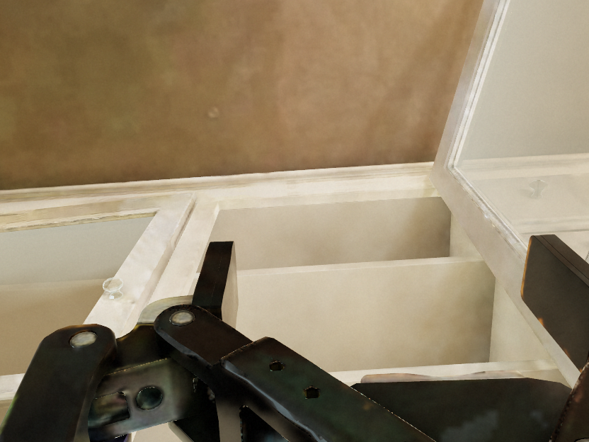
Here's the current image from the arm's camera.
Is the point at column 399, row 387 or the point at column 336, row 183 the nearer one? Between the point at column 399, row 387 and the point at column 336, row 183, the one more in the foreground is the point at column 399, row 387.
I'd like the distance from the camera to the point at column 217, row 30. The distance between the lens and the point at column 217, row 30 is 115.3 centimetres.
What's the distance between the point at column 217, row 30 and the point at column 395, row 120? The real-world distance between the point at column 217, row 30 and the point at column 395, row 120 is approximately 43.5 centimetres.
